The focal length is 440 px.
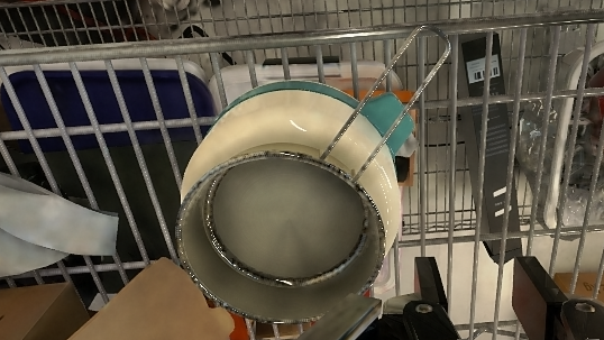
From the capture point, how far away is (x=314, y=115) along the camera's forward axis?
221 millimetres

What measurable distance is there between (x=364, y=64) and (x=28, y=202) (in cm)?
47.5

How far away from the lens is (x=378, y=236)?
0.21 m

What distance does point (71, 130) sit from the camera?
302 millimetres

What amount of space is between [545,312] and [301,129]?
138mm

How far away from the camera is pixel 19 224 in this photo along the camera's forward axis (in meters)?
0.30

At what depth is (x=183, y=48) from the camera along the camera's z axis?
0.27m

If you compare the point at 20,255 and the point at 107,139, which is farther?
the point at 107,139

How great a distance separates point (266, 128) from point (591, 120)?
2.479ft

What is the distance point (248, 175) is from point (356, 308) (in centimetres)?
12.8

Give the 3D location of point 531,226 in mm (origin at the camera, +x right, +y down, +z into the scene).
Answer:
(168, 41, 295)

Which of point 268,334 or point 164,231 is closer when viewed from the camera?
point 164,231

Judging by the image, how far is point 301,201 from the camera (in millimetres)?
234

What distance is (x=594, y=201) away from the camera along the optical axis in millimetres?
773

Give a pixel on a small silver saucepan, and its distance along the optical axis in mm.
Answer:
(311, 221), 238 mm

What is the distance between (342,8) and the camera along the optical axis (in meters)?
0.92

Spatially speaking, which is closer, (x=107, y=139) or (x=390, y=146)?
(x=390, y=146)

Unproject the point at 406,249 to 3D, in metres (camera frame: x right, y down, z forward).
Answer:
(0.292, 0.218, 1.157)
